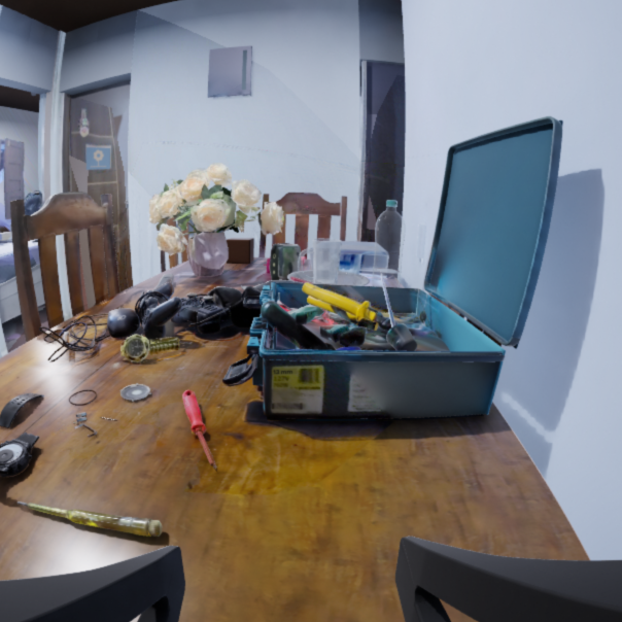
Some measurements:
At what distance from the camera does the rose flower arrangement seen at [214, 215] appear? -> 0.916 metres, roughly.
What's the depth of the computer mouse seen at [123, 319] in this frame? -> It's about 0.614 metres away.
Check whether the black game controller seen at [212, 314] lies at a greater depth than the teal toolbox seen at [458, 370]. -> yes
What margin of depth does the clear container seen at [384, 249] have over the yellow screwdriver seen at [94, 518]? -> The clear container seen at [384, 249] sits 0.789 metres further back.
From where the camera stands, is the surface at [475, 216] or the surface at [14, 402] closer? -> Should be the surface at [14, 402].
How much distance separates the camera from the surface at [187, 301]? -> About 0.682 metres.
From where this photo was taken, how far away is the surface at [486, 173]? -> Around 0.496 metres.
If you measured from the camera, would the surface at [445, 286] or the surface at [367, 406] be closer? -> Closer: the surface at [367, 406]
